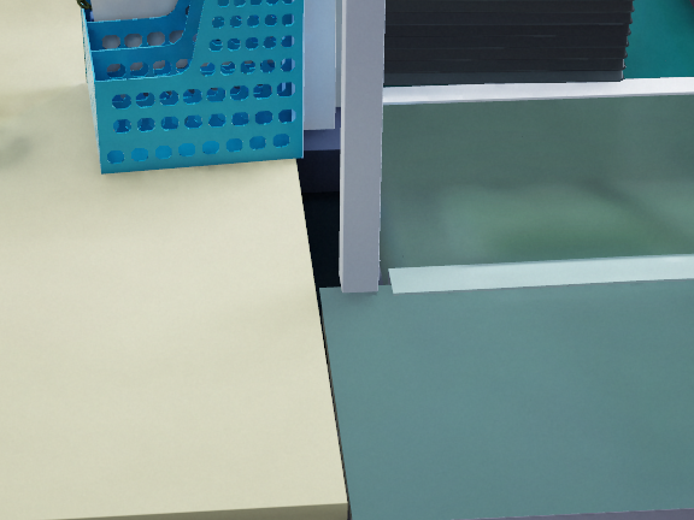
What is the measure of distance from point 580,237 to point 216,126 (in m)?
0.45

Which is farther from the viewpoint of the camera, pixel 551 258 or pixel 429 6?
pixel 429 6

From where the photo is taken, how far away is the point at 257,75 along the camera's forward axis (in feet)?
7.62

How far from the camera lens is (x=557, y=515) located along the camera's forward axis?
1855mm

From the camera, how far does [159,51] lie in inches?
93.33

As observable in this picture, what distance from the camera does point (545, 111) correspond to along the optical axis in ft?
8.29

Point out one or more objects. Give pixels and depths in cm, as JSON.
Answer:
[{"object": "blue file basket", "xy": [245, 4], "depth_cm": 227.0}]

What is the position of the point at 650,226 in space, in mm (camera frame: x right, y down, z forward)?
(353, -39, 2294)

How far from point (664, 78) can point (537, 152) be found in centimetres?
26.5

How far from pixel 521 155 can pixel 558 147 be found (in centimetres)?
5.3

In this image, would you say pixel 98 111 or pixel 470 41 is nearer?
pixel 98 111

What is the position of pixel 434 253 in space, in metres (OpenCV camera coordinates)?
(0.100, -0.008, 2.240)

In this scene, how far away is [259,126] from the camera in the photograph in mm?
2361

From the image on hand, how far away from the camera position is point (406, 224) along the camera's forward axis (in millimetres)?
2292

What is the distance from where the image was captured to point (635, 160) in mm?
2424

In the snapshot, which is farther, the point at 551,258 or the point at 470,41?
the point at 470,41

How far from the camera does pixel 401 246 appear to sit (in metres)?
2.25

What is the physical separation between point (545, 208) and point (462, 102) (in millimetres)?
275
